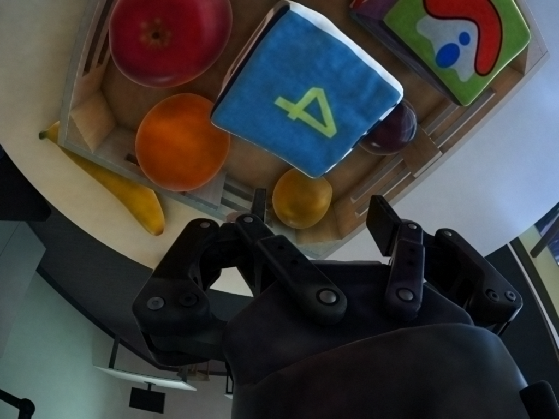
**Question:** From where the camera is, is the yellow rounded fruit seen at (296, 209) the more distant one compared to the orange fruit seen at (167, 147)?
**Answer:** yes

**Question:** From where the camera is, is point (146, 24) the more distant one compared to point (89, 217)?
**Answer:** no

**Question:** From where the camera is, is point (268, 208) the more distant one compared to point (199, 302)?
**Answer:** yes

**Question:** From where the camera is, is point (218, 168) the more distant one compared to point (229, 276)?
**Answer:** no

**Question:** At what distance from the camera does point (201, 88) appear?
**Answer:** 20.3 cm

**Question:** Please determine how far apart the yellow rounded fruit seen at (296, 209) and point (201, 88) are.
**Answer:** 13.2 cm

**Question:** Judging from the image, how far is point (268, 208) from the orange fruit seen at (167, 147)?
**Answer:** 14.3 cm

**Question:** How far apart are point (218, 168) and point (146, 24) in real space, point to point?
**Answer:** 11.3 cm

